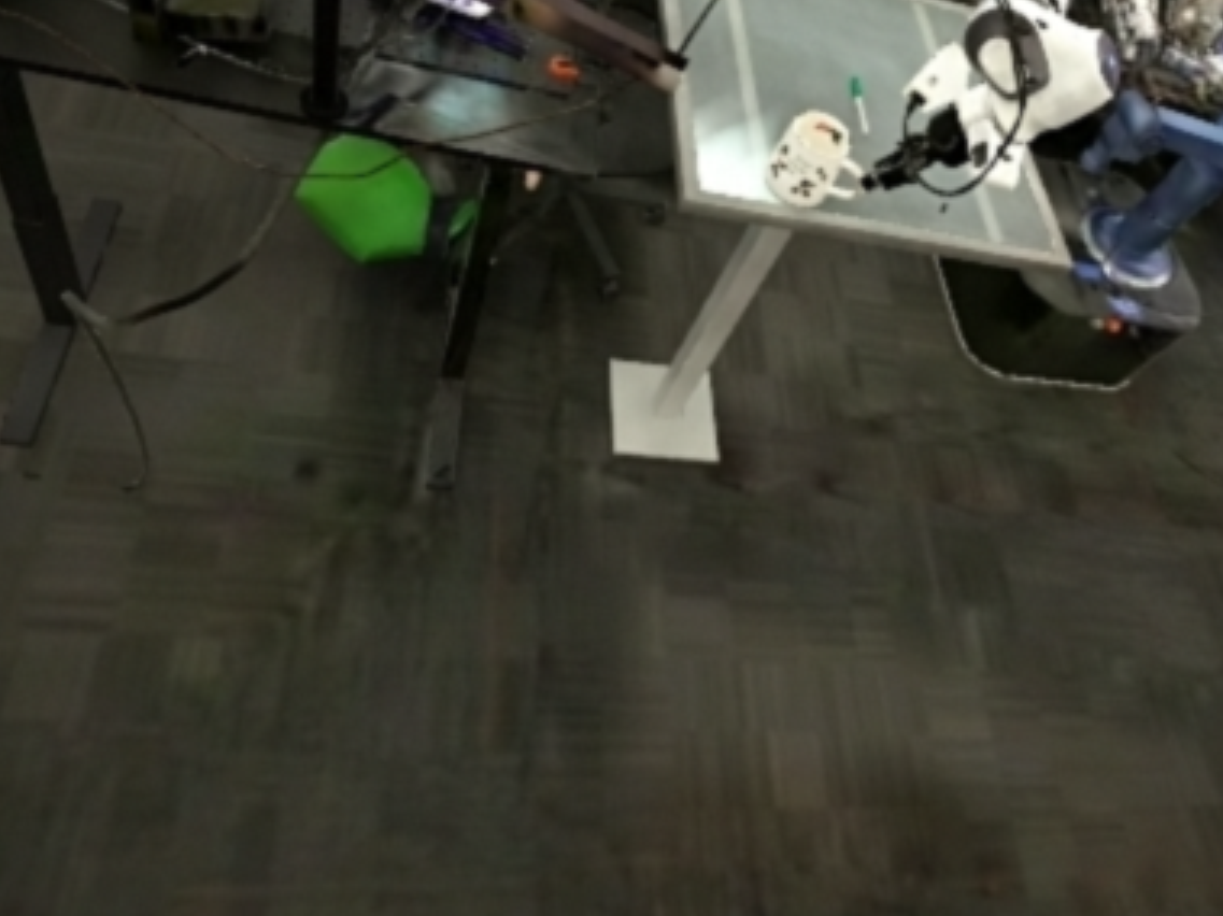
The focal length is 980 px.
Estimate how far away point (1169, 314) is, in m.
2.753
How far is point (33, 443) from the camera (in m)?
1.901
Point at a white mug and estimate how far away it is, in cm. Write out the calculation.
Position in the image: (811, 162)
Edge pixels: (802, 112), (819, 202)
Span in pixels = √((819 - 802)² + (202 - 112)²) = 92 px
Actual span ≈ 12.9 cm
Depth = focal length · actual span / span in pixels = 980 · 12.9 / 92 = 137.4 cm
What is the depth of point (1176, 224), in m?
2.695
